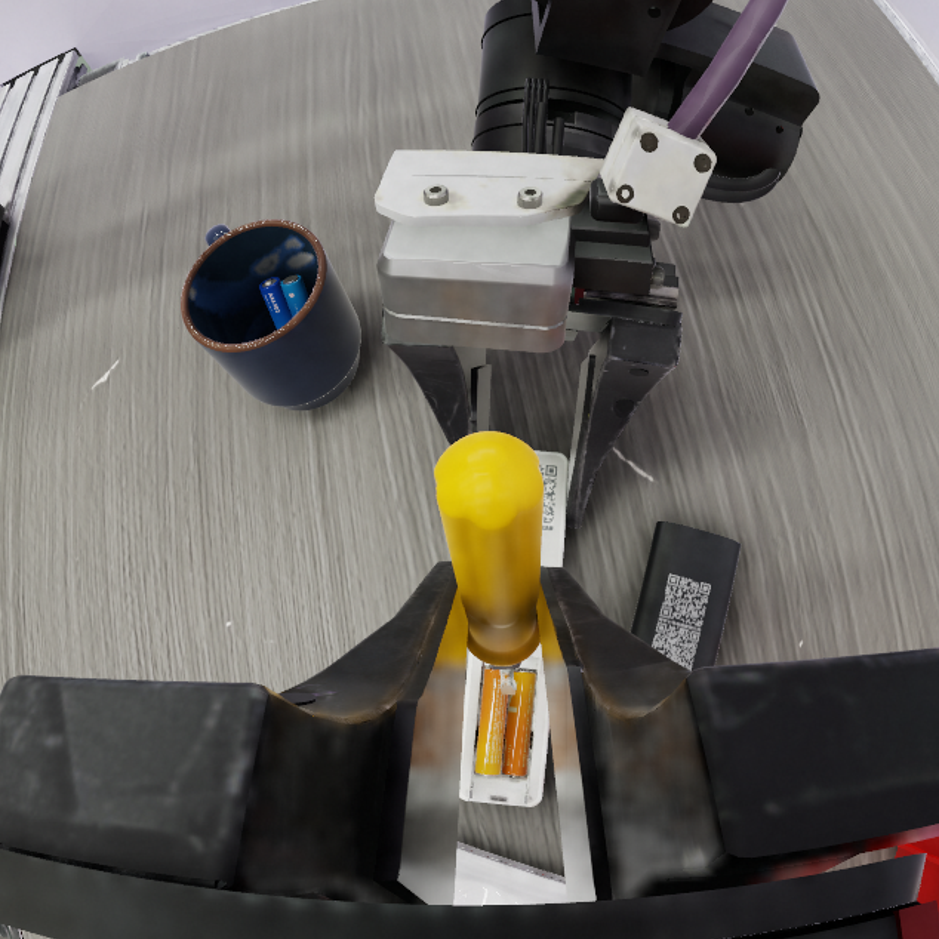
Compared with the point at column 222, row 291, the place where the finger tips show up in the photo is lower.
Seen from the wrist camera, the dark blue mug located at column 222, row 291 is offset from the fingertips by 11.8 centimeters left.
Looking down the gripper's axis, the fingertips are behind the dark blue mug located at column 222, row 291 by 17.0 centimeters.
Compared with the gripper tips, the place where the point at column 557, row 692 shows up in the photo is lower.
